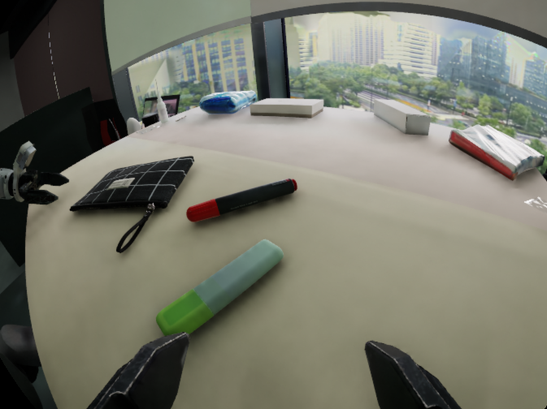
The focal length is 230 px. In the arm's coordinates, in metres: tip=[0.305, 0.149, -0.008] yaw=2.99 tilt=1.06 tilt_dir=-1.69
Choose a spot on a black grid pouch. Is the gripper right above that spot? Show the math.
Black grid pouch: pixel (154, 192)
Where the gripper would land: (282, 369)
Error right in the picture ≈ -0.173 m
Error up in the picture ≈ 0.190 m
Picture right, in the arm's axes = (cos(yaw), sin(yaw)) = (cos(2.99), sin(2.99)) = (-0.989, 0.151)
Picture up, in the arm's axes = (-sin(yaw), cos(yaw)) = (-0.151, -0.989)
Move = error right × picture right + error up × picture up = -0.173 × (-0.989, 0.151) + 0.190 × (-0.151, -0.989) = (0.142, -0.214) m
Target = tip + move = (0.305, 0.149) + (0.142, -0.214) = (0.447, -0.065) m
Distance to move = √(0.142² + (-0.214)²) = 0.257 m
Lined up (within 0.02 m)? 0.257 ≥ 0.02, so no
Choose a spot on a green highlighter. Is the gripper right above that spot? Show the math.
Green highlighter: pixel (223, 290)
Where the gripper would land: (282, 369)
Error right in the picture ≈ -0.040 m
Error up in the picture ≈ 0.052 m
Picture right, in the arm's axes = (cos(yaw), sin(yaw)) = (cos(2.99), sin(2.99)) = (-0.989, 0.151)
Picture up, in the arm's axes = (-sin(yaw), cos(yaw)) = (-0.151, -0.989)
Move = error right × picture right + error up × picture up = -0.040 × (-0.989, 0.151) + 0.052 × (-0.151, -0.989) = (0.032, -0.057) m
Target = tip + move = (0.305, 0.149) + (0.032, -0.057) = (0.337, 0.092) m
Distance to move = √(0.032² + (-0.057)²) = 0.065 m
Lined up (within 0.02 m)? 0.065 ≥ 0.02, so no
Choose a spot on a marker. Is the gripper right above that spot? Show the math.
Marker: pixel (227, 203)
Where the gripper would land: (282, 369)
Error right in the picture ≈ -0.060 m
Error up in the picture ≈ 0.157 m
Picture right, in the arm's axes = (cos(yaw), sin(yaw)) = (cos(2.99), sin(2.99)) = (-0.989, 0.151)
Picture up, in the arm's axes = (-sin(yaw), cos(yaw)) = (-0.151, -0.989)
Move = error right × picture right + error up × picture up = -0.060 × (-0.989, 0.151) + 0.157 × (-0.151, -0.989) = (0.036, -0.164) m
Target = tip + move = (0.305, 0.149) + (0.036, -0.164) = (0.341, -0.015) m
Distance to move = √(0.036² + (-0.164)²) = 0.168 m
Lined up (within 0.02 m)? 0.168 ≥ 0.02, so no
